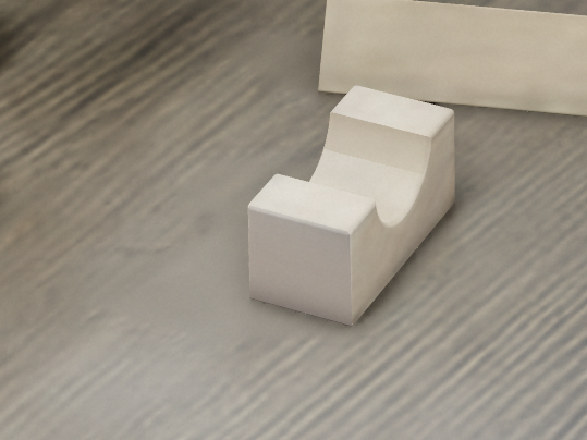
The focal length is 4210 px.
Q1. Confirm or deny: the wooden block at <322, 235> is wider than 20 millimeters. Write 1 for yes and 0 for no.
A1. 1

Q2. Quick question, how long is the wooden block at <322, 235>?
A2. About 69 millimeters

